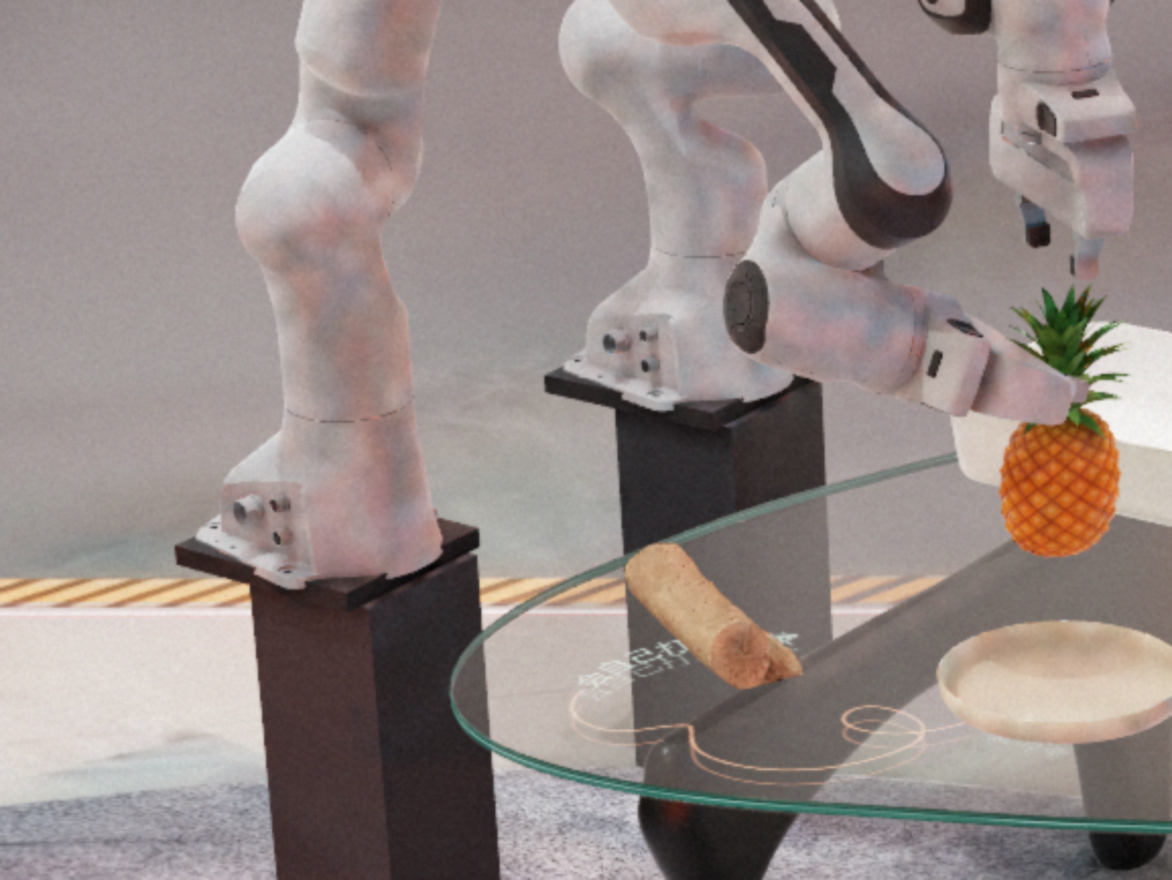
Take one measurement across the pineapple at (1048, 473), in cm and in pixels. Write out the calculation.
Physical span ≈ 9.6 cm
Edge pixels: (1001, 473), (1121, 473)
Span in the image = 1121 - 1001 = 120 px
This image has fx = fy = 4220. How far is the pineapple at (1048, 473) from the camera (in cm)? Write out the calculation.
Depth = focal length · physical span / span in the image = 4220 · 9.6 / 120 = 337.6 cm
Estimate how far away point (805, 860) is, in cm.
390.1
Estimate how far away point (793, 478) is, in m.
3.992
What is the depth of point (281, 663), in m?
3.644
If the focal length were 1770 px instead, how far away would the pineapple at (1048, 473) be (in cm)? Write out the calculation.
Depth = focal length · physical span / span in the image = 1770 · 9.6 / 120 = 141.6 cm
